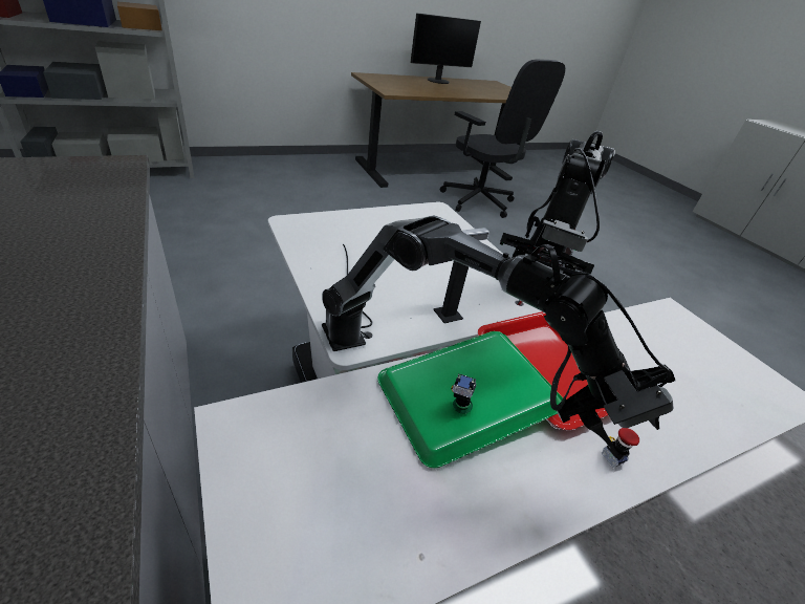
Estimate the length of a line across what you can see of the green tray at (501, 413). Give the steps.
Actual size: about 30.8 cm
Edge pixels: (400, 423), (531, 363)
Size in the image = sqrt((531 - 400)^2 + (423 - 363)^2) = 144 px
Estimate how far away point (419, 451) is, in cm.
77.2
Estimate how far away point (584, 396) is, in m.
0.61
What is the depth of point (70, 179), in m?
1.22
